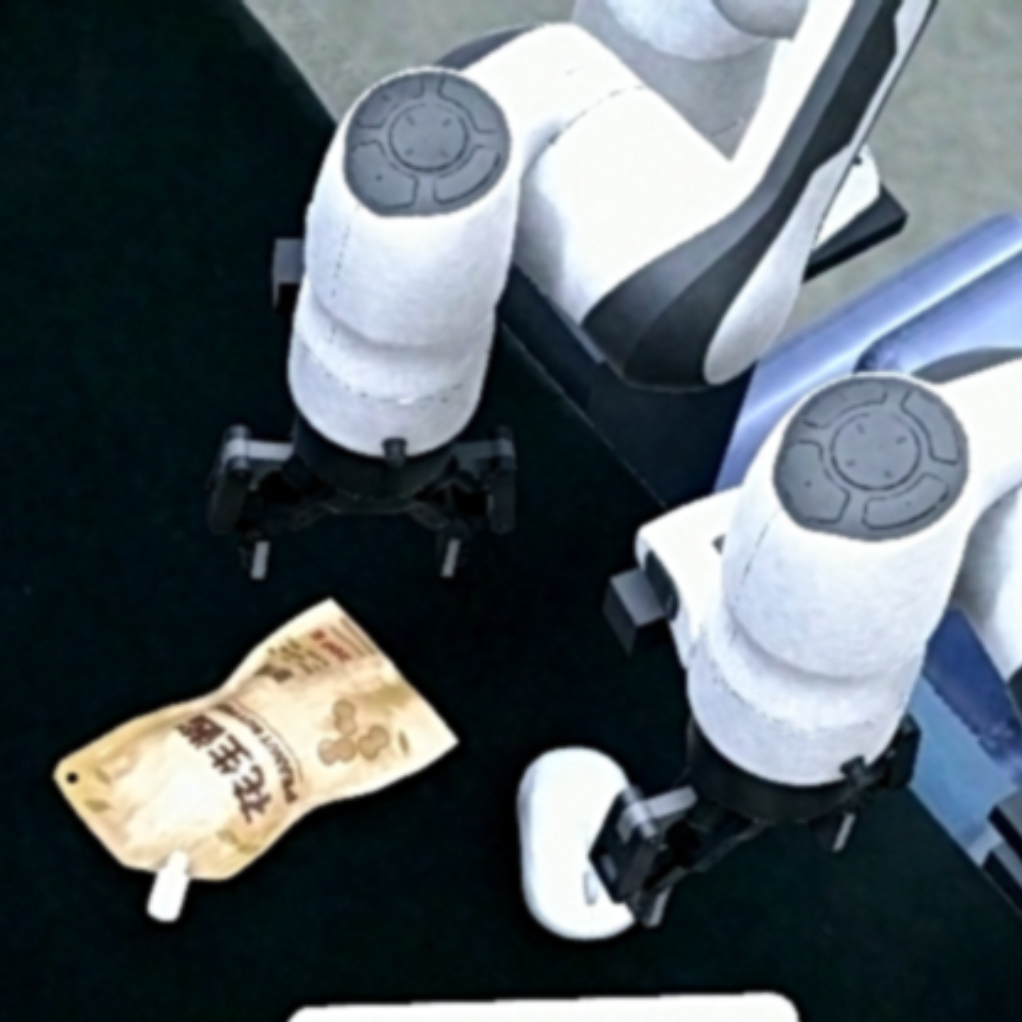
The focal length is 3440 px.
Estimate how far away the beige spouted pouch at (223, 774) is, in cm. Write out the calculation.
Real span ≈ 18.5 cm
Opposite edges: (106, 846), (396, 669)
Span in pixels = √((396 - 106)² + (846 - 669)²) = 340 px
Distance from the camera = focal length × real span / span in pixels = 3440 × 18.5 / 340 = 187.2 cm
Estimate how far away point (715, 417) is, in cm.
212.1
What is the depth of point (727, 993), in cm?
176.9
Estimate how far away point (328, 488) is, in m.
1.621
